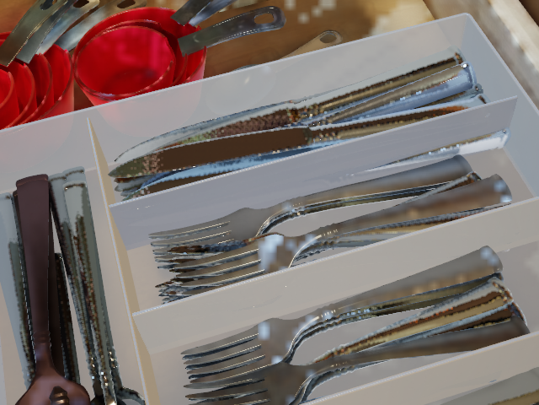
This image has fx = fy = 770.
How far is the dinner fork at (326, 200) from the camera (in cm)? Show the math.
Actual span ≈ 18.5 cm
Endpoints: (168, 244), (468, 162)
Span in the image = √((468 - 168)² + (244 - 162)²) = 311 px
Distance from the camera = focal length · actual span / span in the image = 770 · 18.5 / 311 = 45.8 cm
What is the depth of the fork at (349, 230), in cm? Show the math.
Actual span ≈ 18.7 cm
Endpoints: (189, 277), (506, 185)
Span in the image = √((506 - 189)² + (277 - 185)²) = 330 px
Distance from the camera = focal length · actual span / span in the image = 770 · 18.7 / 330 = 43.6 cm
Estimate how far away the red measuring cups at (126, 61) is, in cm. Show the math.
Actual span ≈ 6.4 cm
Endpoints: (75, 74), (172, 50)
Span in the image = √((172 - 75)² + (74 - 50)²) = 100 px
Distance from the camera = focal length · actual span / span in the image = 770 · 6.4 / 100 = 49.3 cm
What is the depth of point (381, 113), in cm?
48.5
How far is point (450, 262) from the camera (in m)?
0.420
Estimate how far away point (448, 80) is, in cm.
48.8
